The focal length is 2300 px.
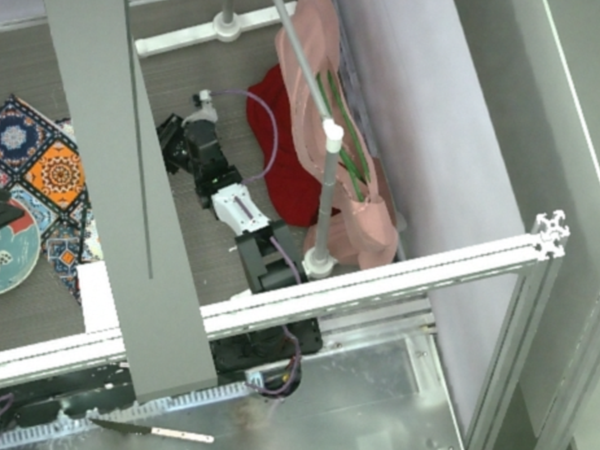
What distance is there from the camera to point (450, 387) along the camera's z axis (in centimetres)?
431.7

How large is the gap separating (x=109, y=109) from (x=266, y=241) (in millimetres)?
1483

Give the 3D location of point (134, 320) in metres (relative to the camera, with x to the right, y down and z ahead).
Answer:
(-0.168, 0.097, 2.331)

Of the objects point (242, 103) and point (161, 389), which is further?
point (242, 103)

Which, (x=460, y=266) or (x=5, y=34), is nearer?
(x=460, y=266)

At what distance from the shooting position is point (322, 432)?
13.866 feet

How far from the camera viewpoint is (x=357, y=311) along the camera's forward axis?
4332mm

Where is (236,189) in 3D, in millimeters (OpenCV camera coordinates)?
(-111, -61, 4038)

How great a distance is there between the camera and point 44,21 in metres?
4.561

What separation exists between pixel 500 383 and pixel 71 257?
0.941 meters

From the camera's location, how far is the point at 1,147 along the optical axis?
14.517 feet

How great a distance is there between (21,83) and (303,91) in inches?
27.03

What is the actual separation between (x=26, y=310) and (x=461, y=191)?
0.958m

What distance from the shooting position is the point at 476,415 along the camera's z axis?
13.385 feet

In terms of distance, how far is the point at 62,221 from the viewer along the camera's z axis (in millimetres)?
4371

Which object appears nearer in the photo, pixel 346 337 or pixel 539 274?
pixel 539 274

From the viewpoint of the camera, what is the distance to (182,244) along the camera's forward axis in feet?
7.755
